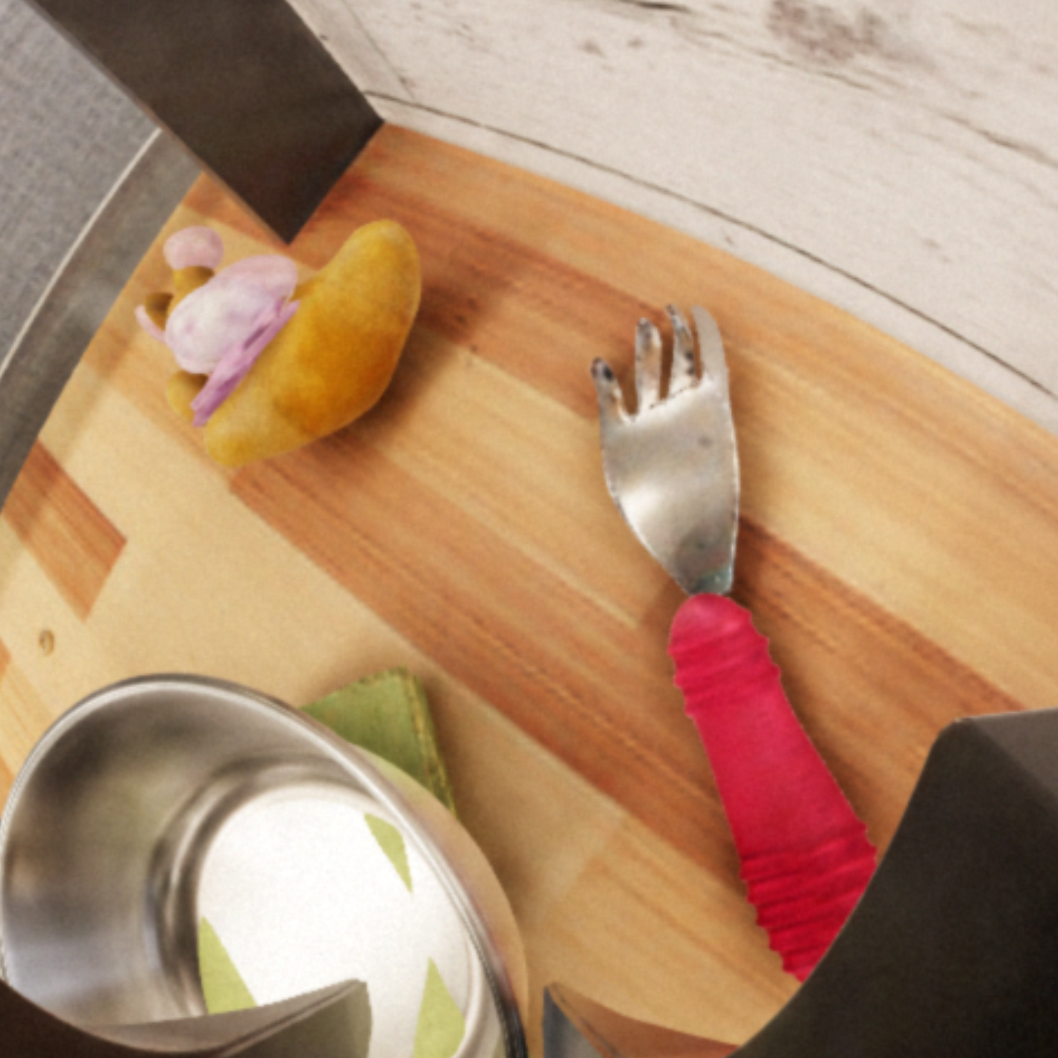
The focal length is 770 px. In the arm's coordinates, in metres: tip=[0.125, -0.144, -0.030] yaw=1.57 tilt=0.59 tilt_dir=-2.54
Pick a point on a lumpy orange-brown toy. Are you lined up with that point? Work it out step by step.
Lumpy orange-brown toy: pixel (323, 356)
Where the gripper would land: (499, 962)
Offset right in the picture ≈ -0.034 m
Offset up in the picture ≈ 0.119 m
Picture right, in the arm's axes = (cos(yaw), sin(yaw)) = (cos(1.57), sin(1.57)) = (0.001, 1.000)
Picture up, in the arm's axes = (-sin(yaw), cos(yaw)) = (-1.000, 0.001)
Move = offset right × picture right + offset up × picture up = -0.034 × (0.001, 1.000) + 0.119 × (-1.000, 0.001) = (-0.119, -0.034) m
Goal = tip + move = (0.125, -0.144) + (-0.119, -0.034) = (0.006, -0.178) m
Length of the move = √((-0.119)² + (-0.034)²) = 0.124 m
Lined up (within 0.02 m)? 0.124 ≥ 0.02, so no
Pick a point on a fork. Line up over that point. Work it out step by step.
Fork: pixel (775, 779)
Where the gripper would land: (499, 962)
Offset right in the picture ≈ 0.050 m
Offset up in the picture ≈ 0.037 m
Picture right, in the arm's axes = (cos(yaw), sin(yaw)) = (cos(1.57), sin(1.57)) = (0.001, 1.000)
Picture up, in the arm's axes = (-sin(yaw), cos(yaw)) = (-1.000, 0.001)
Move = offset right × picture right + offset up × picture up = 0.050 × (0.001, 1.000) + 0.037 × (-1.000, 0.001) = (-0.037, 0.050) m
Goal = tip + move = (0.125, -0.144) + (-0.037, 0.050) = (0.088, -0.094) m
Length of the move = √((-0.037)² + 0.050²) = 0.062 m
Lined up before moving (within 0.02 m)? 0.062 ≥ 0.02, so no
